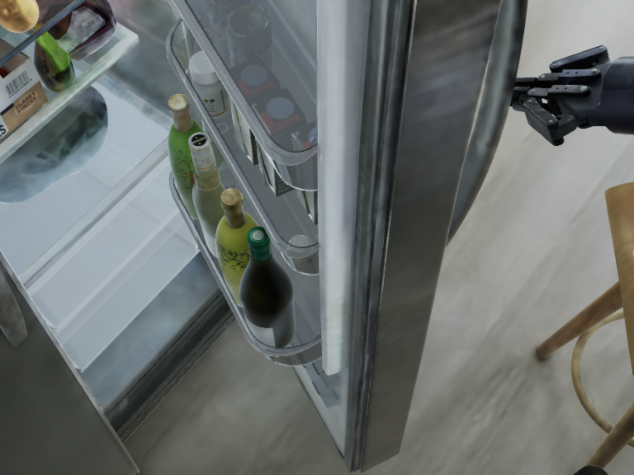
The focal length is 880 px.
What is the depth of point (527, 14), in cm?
255.4
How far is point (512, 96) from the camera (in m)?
0.918
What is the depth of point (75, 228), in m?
1.473
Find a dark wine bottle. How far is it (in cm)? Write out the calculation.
Position in the image: (269, 298)
Edges: (239, 288), (293, 285)
Size in the image = sqrt((293 - 239)**2 + (288 - 285)**2) = 54 px
Physical size ~ 7.3 cm
Distance = focal length * physical size / size in the image = 880 * 7.3 / 54 = 119.0 cm
